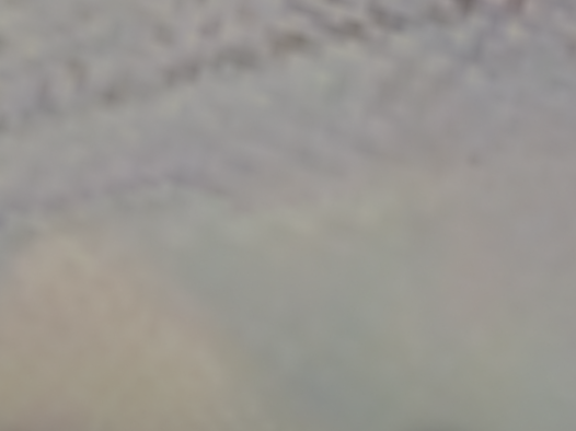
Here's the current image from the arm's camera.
Input: Along the approach axis only, how far from the fingertips to the spot at (479, 0)? Measure in centimetres.
Output: 0.7 centimeters.
Input: From the wrist camera, does the spot at (479, 0) show up left or right of the gripper?
(A) left
(B) right
Output: (B)
